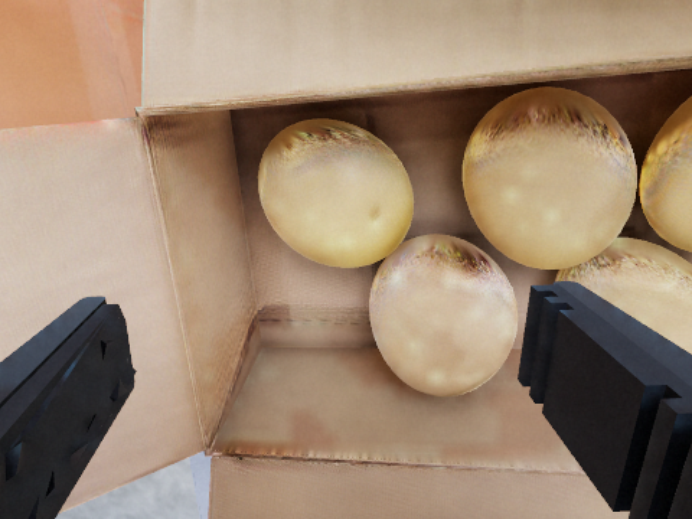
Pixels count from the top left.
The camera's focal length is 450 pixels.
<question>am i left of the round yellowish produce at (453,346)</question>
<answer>yes</answer>
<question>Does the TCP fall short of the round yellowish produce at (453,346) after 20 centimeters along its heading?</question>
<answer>no</answer>
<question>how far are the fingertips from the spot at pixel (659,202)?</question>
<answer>13.2 centimeters</answer>
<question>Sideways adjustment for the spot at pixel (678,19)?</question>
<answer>7.3 centimeters to the right</answer>
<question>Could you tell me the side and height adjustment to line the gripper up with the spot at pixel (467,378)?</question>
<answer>4.9 centimeters to the right, 5.4 centimeters down</answer>
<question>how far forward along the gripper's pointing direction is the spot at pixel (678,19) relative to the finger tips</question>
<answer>4.4 centimeters</answer>
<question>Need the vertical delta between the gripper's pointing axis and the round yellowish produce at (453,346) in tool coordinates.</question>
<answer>4.2 centimeters down</answer>
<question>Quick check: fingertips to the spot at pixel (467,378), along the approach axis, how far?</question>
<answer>6.8 centimeters</answer>
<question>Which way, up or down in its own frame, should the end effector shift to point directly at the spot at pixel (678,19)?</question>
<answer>up</answer>
